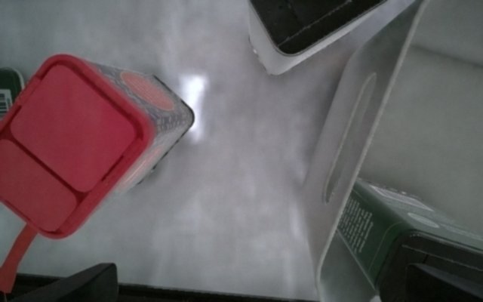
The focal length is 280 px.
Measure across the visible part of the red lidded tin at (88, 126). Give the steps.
Actual size ≈ 8.0 cm
Edges: (13, 212), (138, 71)
Size in pixels = sqrt((138 - 13)^2 + (212 - 71)^2) = 188 px
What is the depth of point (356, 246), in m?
0.132
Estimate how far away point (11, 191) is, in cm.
10.8
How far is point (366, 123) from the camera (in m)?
0.100
